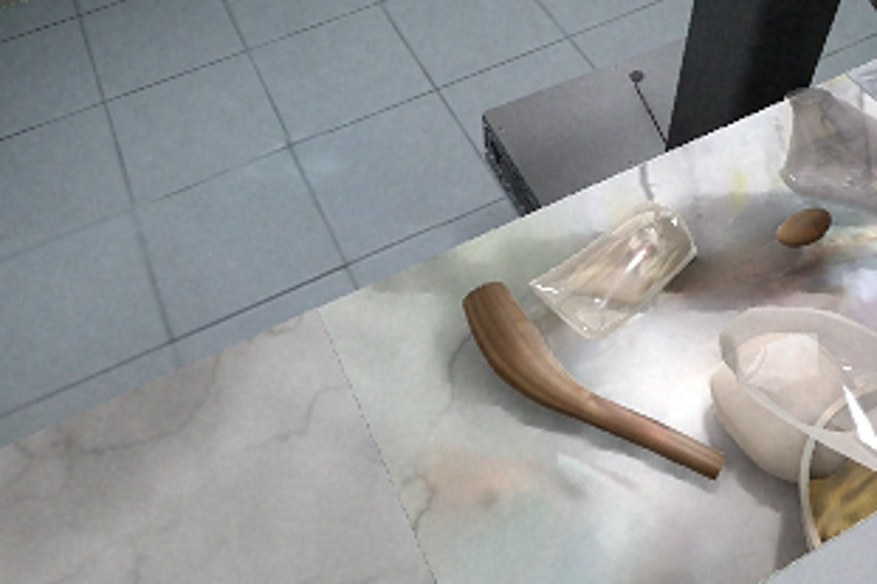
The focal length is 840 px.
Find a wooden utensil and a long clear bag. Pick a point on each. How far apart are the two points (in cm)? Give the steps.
Wooden utensil: at (554, 387), depth ≈ 69.1 cm
Long clear bag: at (833, 162), depth ≈ 67.5 cm
Difference in the image plane ≈ 29.0 cm
Depth difference = 69.1 - 67.5 = 1.6 cm
Distance = √(difference in the image plane² + depth difference²) = √(29.0² + 1.6²) = 29.0 cm
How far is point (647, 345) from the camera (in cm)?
75.0
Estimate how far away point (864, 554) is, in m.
0.340
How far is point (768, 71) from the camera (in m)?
1.133
